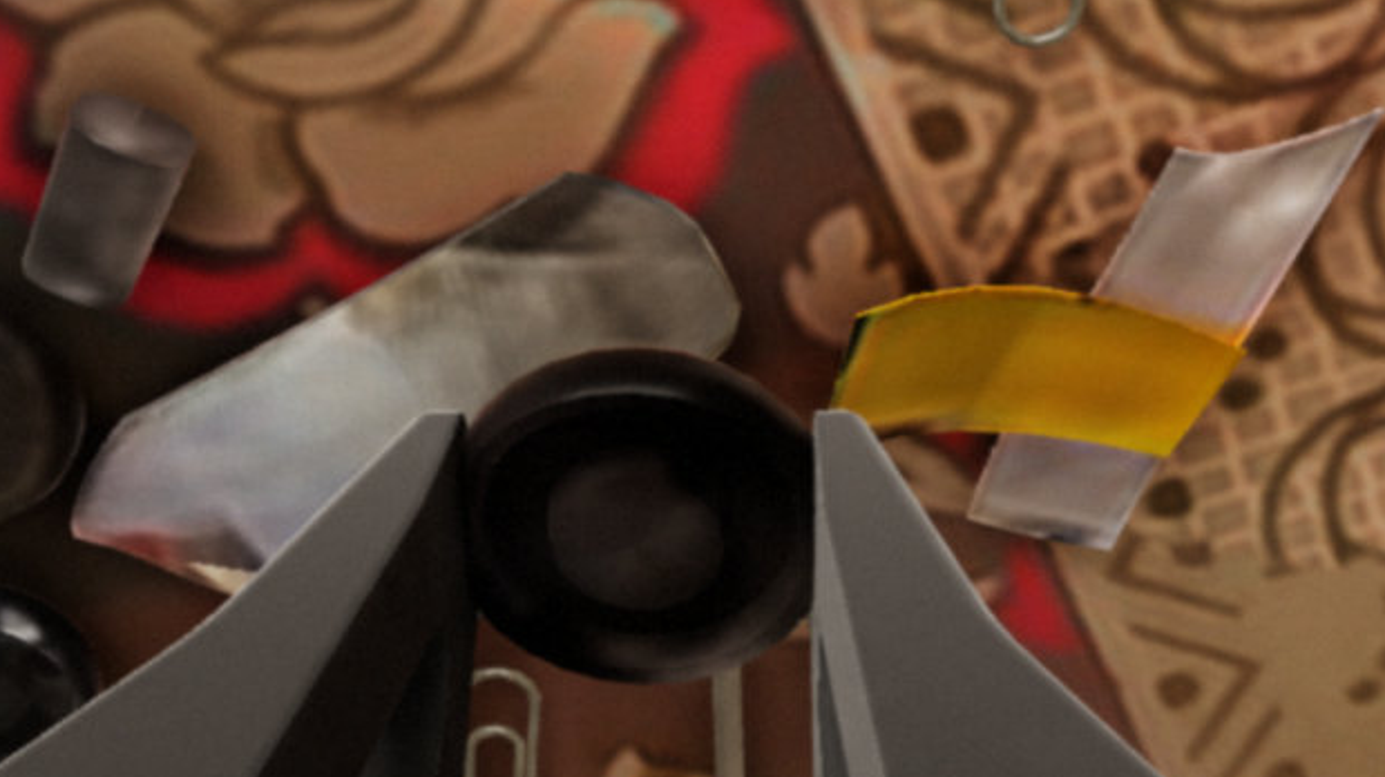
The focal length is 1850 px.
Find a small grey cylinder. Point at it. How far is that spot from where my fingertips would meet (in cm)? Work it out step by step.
Where the fingertips would meet: pixel (643, 480), depth ≈ 12.9 cm
Small grey cylinder: pixel (99, 199), depth ≈ 16.7 cm
Ahead = object depth - fingertip depth = 16.7 - 12.9 = 3.8 cm
Right of the fingertips ≈ -5.1 cm
Down from the fingertips ≈ -2.1 cm
Total distance = sqrt(ahead^2 + right^2 + down^2) = sqrt(3.8^2 + (-5.1)^2 + (-2.1)^2) = 6.7 cm
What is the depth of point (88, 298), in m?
0.173
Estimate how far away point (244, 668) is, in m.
0.088
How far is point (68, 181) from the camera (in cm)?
16.6
